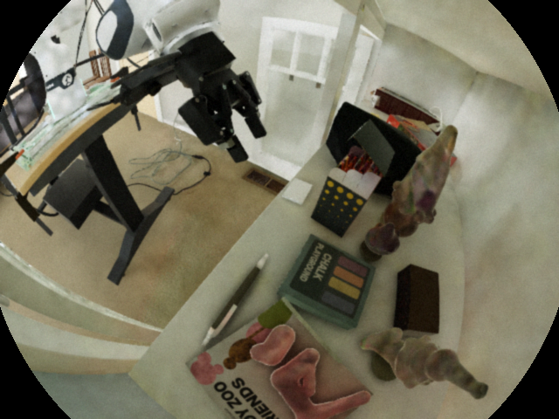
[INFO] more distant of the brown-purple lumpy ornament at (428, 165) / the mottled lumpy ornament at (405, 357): the brown-purple lumpy ornament
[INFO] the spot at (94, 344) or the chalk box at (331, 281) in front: the spot at (94, 344)
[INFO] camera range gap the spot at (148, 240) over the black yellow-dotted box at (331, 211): 0.672 m
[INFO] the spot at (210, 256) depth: 0.956 m
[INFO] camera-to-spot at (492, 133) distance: 0.293 m
